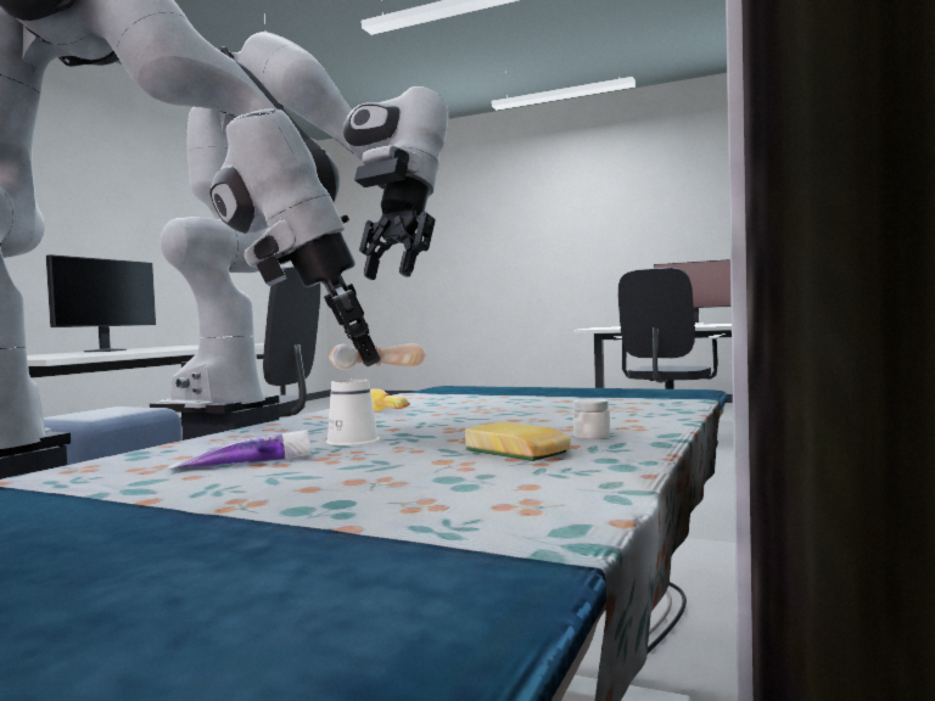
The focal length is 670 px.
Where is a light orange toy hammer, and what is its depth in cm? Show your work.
Position in the image: (398, 357)
Edge pixels: (378, 354), (425, 354)
Apparent size = 425 - 378 = 47 px
Real size ≈ 6.3 cm
Distance = focal length * real size / apparent size = 670 * 6.3 / 47 = 89.8 cm
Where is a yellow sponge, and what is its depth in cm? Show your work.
Position in the image: (533, 447)
Edge pixels: (465, 436), (569, 447)
Apparent size = sqrt((569 - 465)^2 + (447 - 436)^2) = 105 px
Real size ≈ 13.2 cm
Distance = focal length * real size / apparent size = 670 * 13.2 / 105 = 84.2 cm
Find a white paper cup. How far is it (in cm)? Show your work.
Position in the image: (360, 427)
Edge pixels: (353, 379), (353, 445)
Apparent size = 445 - 379 = 66 px
Real size ≈ 9.0 cm
Distance = focal length * real size / apparent size = 670 * 9.0 / 66 = 91.4 cm
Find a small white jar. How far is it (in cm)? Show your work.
Position in the image: (586, 424)
Edge pixels: (573, 424), (609, 424)
Apparent size = 609 - 573 = 36 px
Real size ≈ 4.9 cm
Distance = focal length * real size / apparent size = 670 * 4.9 / 36 = 91.2 cm
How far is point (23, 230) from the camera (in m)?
1.007
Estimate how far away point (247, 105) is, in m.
0.966
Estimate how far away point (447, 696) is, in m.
0.302
